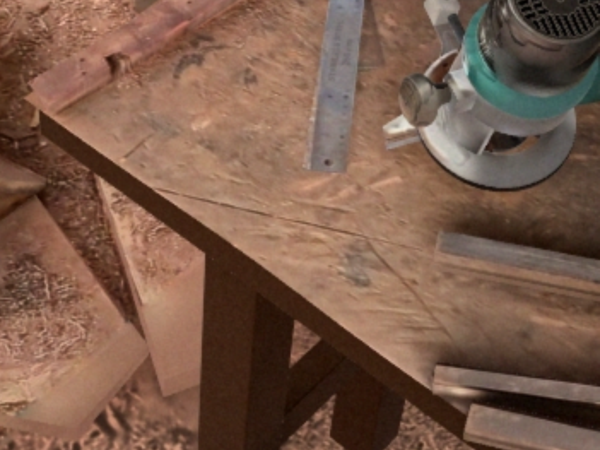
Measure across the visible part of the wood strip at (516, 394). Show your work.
True span ~ 2.8 cm
Edge pixels: (515, 406), (520, 373)
Span in pixels = sqrt((520 - 515)**2 + (406 - 373)**2) = 33 px
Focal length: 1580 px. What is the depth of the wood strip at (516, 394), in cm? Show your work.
Distance = focal length * true span / span in pixels = 1580 * 2.8 / 33 = 134.1 cm
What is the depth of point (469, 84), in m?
1.386
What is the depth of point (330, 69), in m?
1.548
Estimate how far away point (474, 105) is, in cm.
139.9
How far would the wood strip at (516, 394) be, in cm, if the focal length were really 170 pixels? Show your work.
Distance = focal length * true span / span in pixels = 170 * 2.8 / 33 = 14.4 cm
